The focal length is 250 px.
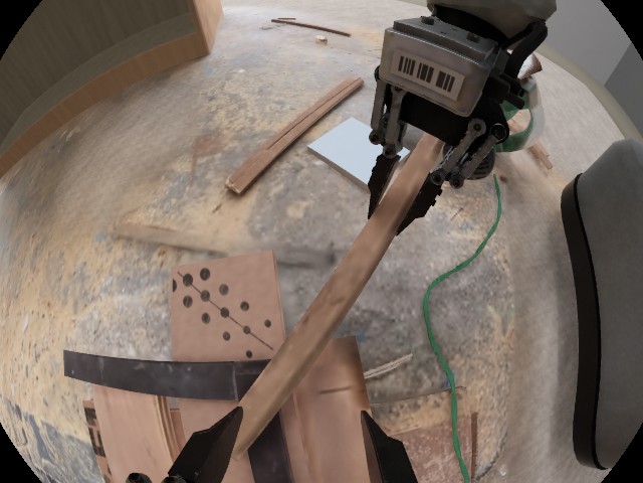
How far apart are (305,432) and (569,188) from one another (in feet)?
1.886

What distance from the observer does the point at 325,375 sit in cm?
22.7

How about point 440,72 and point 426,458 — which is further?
point 426,458

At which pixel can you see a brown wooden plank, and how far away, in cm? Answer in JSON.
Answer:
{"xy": [250, 318], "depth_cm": 22.0}

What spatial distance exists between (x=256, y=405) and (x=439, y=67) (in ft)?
0.686

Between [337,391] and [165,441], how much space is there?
0.187 metres

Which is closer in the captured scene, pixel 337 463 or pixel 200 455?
pixel 200 455

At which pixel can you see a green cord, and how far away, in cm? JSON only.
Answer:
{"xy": [462, 464], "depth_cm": 19.3}

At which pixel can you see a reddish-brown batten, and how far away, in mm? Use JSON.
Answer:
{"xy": [263, 152], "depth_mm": 414}

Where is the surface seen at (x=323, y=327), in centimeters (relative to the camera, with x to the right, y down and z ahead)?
(0.1, 6.0, 17.0)

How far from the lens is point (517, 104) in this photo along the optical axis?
0.210 ft

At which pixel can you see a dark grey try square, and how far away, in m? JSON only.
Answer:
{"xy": [149, 380], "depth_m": 0.186}

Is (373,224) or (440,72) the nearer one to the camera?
(440,72)

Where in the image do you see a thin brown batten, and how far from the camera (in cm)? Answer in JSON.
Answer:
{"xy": [310, 325], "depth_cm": 17.1}

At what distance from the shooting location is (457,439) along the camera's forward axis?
20.9 cm

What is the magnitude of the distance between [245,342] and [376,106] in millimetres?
216

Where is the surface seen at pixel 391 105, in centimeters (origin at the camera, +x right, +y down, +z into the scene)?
(4.3, -8.4, 13.8)

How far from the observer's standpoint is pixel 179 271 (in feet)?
0.783

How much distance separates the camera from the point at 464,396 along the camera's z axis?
9.31 inches

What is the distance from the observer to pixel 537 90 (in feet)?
0.915

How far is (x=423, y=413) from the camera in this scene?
23.2cm

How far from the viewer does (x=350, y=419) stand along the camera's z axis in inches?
8.10
